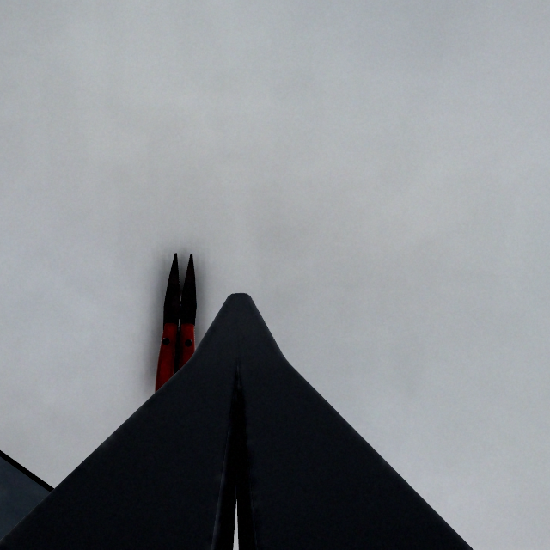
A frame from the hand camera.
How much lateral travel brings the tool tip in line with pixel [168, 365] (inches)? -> 1.2 in to the left
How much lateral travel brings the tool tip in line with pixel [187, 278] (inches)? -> 0.8 in to the left
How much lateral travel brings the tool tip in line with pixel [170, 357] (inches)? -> 1.1 in to the left
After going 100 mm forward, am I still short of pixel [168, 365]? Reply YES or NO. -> NO
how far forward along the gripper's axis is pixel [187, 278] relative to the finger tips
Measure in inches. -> 3.0 in
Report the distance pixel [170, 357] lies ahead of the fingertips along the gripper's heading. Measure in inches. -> 2.3 in
